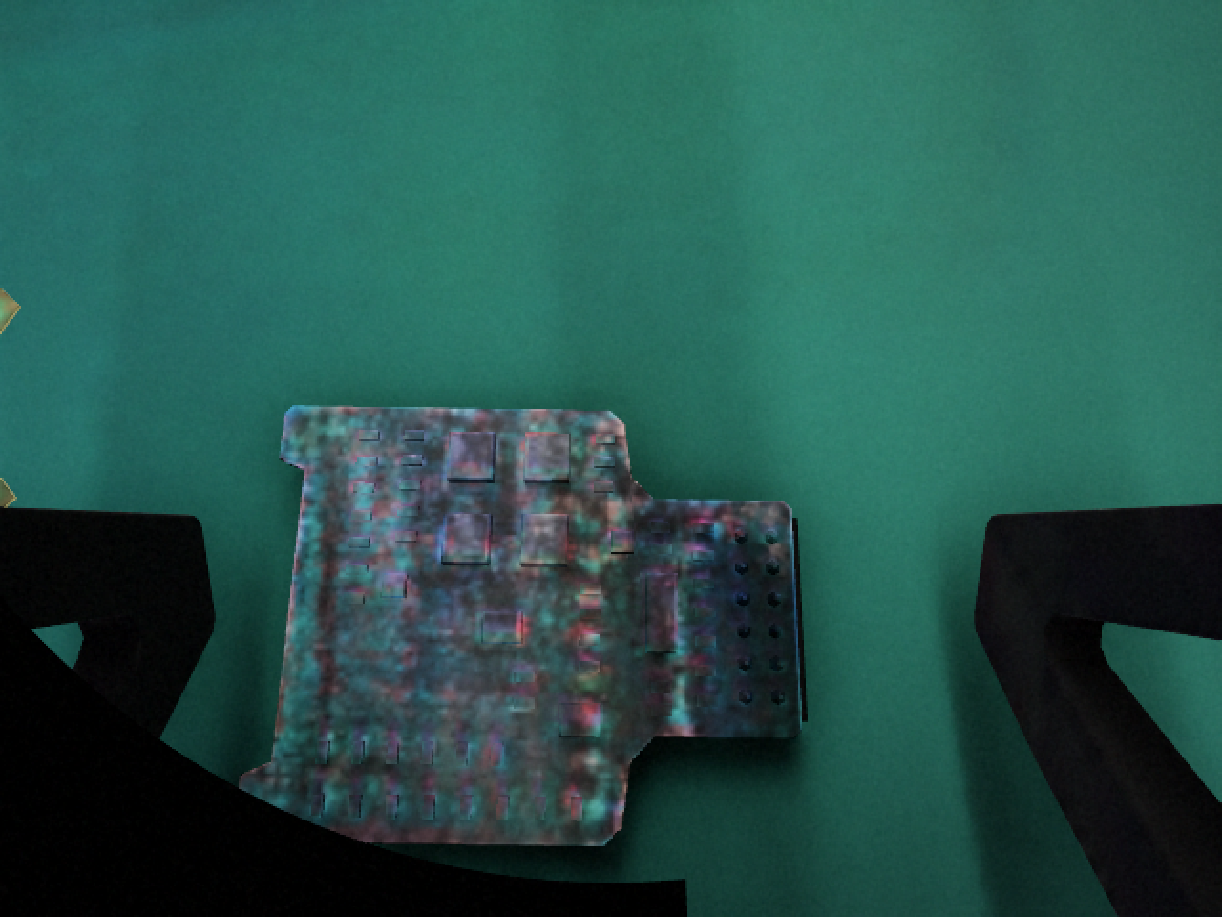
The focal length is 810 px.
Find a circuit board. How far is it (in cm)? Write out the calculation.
Position in the image: (484, 532)
Opposite edges: (286, 623), (803, 631)
Apparent span = √((803 - 286)² + (631 - 623)²) = 517 px
Actual span ≈ 6.5 cm
Depth = focal length × actual span / apparent span = 810 × 6.5 / 517 = 10.2 cm
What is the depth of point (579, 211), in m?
0.13
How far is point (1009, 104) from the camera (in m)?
0.13
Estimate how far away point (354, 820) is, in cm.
9.6
